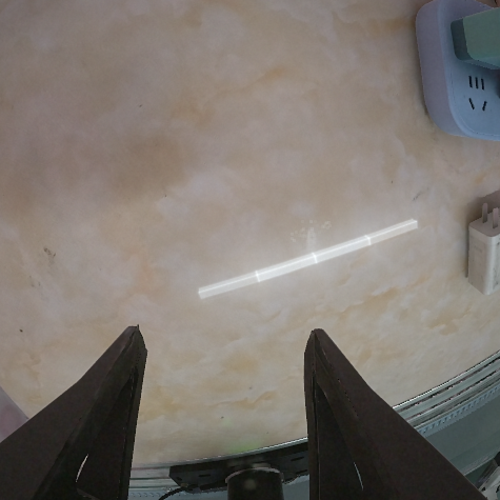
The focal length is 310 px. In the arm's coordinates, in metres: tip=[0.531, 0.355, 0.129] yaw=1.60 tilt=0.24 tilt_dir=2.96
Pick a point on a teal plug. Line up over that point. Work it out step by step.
Teal plug: pixel (493, 52)
Where the gripper would land: (220, 242)
Offset right in the picture ≈ 0.143 m
Offset up in the picture ≈ 0.128 m
Picture right, in the arm's axes = (cos(yaw), sin(yaw)) = (cos(1.60), sin(1.60)) = (-0.029, 1.000)
Picture up, in the arm's axes = (-sin(yaw), cos(yaw)) = (-1.000, -0.029)
Move = offset right × picture right + offset up × picture up = 0.143 × (-0.029, 1.000) + 0.128 × (-1.000, -0.029) = (-0.132, 0.139) m
New position = tip + move = (0.531, 0.355) + (-0.132, 0.139) = (0.399, 0.494) m
Length of the move = √((-0.132)² + 0.139²) = 0.192 m
Already lined up (within 0.02 m)? 0.192 ≥ 0.02, so no
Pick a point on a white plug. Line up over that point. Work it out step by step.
White plug: pixel (485, 272)
Where the gripper would land: (220, 242)
Offset right in the picture ≈ 0.212 m
Offset up in the picture ≈ -0.018 m
Picture right, in the arm's axes = (cos(yaw), sin(yaw)) = (cos(1.60), sin(1.60)) = (-0.029, 1.000)
Picture up, in the arm's axes = (-sin(yaw), cos(yaw)) = (-1.000, -0.029)
Move = offset right × picture right + offset up × picture up = 0.212 × (-0.029, 1.000) + (-0.018) × (-1.000, -0.029) = (0.012, 0.213) m
New position = tip + move = (0.531, 0.355) + (0.012, 0.213) = (0.543, 0.568) m
Length of the move = √(0.012² + 0.213²) = 0.213 m
Already lined up (within 0.02 m)? 0.213 ≥ 0.02, so no
